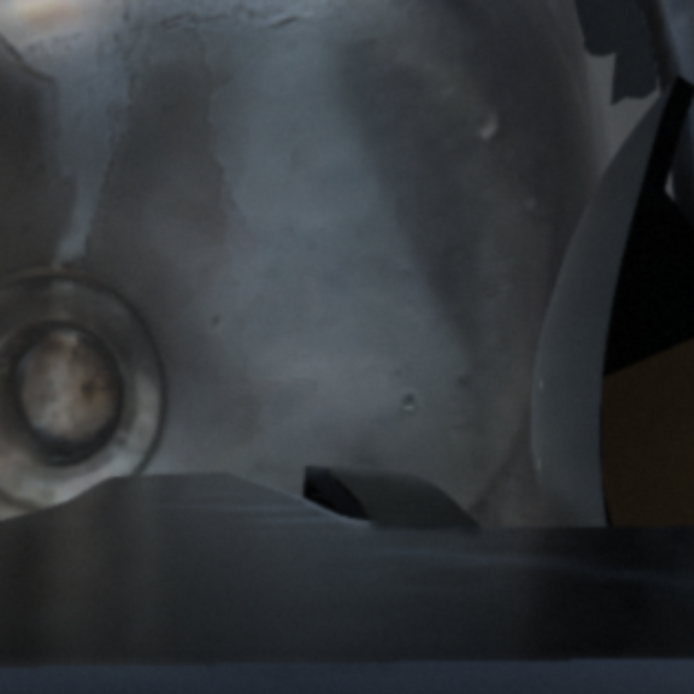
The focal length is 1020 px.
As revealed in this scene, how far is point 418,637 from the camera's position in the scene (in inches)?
0.98

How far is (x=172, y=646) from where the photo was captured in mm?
24

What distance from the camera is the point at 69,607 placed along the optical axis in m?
0.03

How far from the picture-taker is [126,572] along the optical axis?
3.8cm

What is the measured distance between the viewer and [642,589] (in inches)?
1.26

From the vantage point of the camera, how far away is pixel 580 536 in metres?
0.05

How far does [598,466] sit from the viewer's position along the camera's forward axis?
0.15 metres

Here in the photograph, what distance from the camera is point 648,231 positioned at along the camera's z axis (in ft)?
0.49
